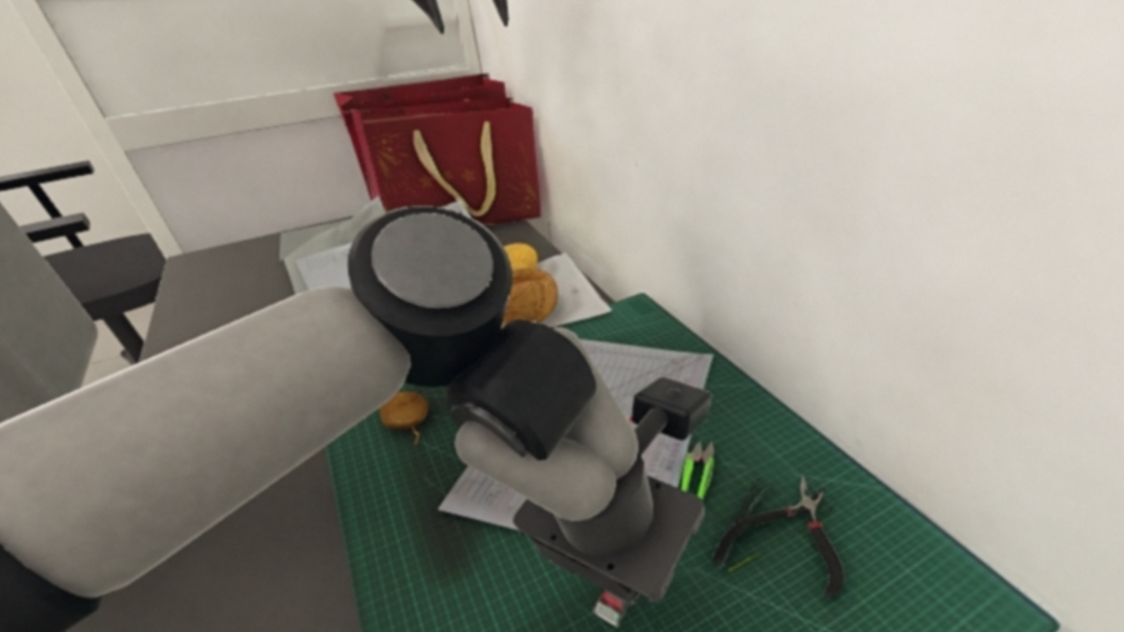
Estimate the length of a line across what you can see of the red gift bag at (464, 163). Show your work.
Physical size ≈ 29.5 cm
Endpoints: (366, 171), (535, 158)
Size in pixels = sqrt((535 - 366)^2 + (171 - 158)^2) = 169 px
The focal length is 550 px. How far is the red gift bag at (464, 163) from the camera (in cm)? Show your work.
Depth = focal length * physical size / size in pixels = 550 * 29.5 / 169 = 96.0 cm
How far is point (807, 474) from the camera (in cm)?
52.6
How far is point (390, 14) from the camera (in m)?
1.000
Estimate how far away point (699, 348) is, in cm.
69.6
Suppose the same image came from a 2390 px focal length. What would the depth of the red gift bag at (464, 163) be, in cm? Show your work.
Depth = focal length * physical size / size in pixels = 2390 * 29.5 / 169 = 417.2 cm
